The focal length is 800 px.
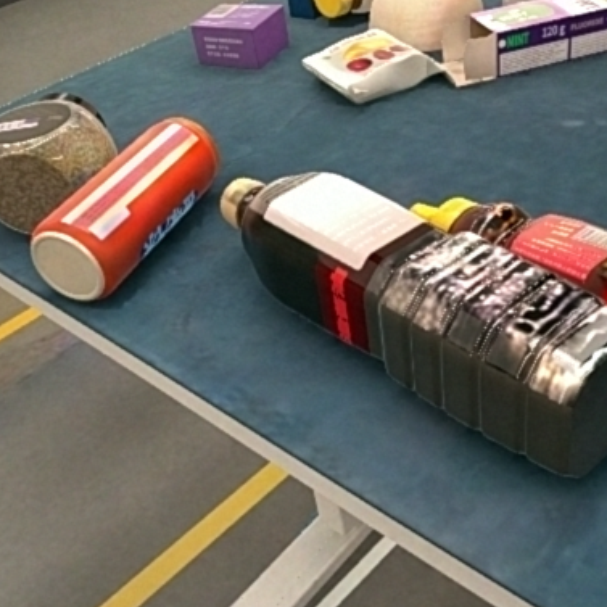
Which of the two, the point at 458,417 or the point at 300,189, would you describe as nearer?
the point at 458,417

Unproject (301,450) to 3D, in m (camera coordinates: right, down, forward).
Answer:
(0.000, 0.068, 0.375)

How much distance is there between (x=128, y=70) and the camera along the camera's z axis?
810 millimetres

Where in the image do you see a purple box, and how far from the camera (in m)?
[214,34], 0.762 m

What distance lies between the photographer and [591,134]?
57.2 cm

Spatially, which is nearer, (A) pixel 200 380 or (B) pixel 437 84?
(A) pixel 200 380

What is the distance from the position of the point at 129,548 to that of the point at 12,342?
0.64 metres

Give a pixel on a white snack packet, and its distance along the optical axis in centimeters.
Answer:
(367, 79), 65.6 centimeters

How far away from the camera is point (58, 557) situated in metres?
1.24

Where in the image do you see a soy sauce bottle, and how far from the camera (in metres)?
[485,343], 0.323 metres

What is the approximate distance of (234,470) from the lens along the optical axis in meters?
1.32

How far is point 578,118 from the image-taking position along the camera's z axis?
0.59 meters

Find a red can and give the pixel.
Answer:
[182, 161]

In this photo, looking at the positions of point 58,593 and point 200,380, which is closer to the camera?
point 200,380

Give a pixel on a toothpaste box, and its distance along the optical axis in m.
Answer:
(480, 41), 0.647 m

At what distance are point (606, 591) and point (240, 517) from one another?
1.00 meters

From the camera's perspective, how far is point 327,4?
810 mm

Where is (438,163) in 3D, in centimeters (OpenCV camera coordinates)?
(9.7, -10.1, 57.1)

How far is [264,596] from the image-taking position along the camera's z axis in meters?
1.09

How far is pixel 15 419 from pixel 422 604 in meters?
0.83

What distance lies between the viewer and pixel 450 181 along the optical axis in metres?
0.55

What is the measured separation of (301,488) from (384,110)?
2.515 feet
